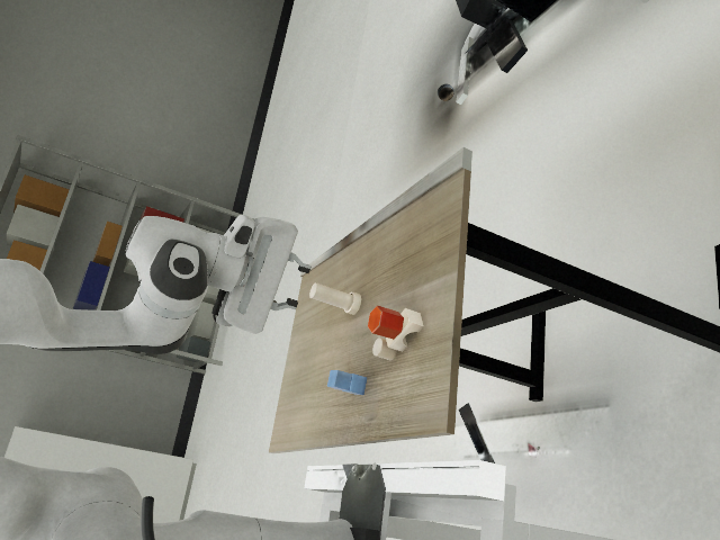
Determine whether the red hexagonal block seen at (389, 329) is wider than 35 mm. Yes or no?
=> yes
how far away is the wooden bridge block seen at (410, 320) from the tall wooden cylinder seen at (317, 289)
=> 251 mm
